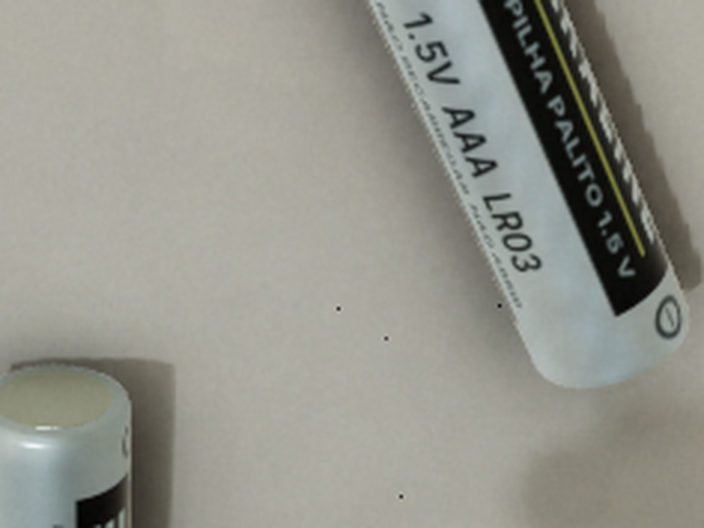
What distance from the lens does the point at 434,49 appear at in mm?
91

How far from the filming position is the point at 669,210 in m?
0.109

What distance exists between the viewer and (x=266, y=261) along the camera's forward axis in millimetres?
106

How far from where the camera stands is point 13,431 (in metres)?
0.098

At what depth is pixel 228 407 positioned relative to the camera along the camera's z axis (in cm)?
11.0

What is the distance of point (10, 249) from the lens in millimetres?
103

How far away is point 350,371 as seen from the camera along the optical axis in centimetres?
11.0

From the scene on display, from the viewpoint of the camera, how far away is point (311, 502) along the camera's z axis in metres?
0.115
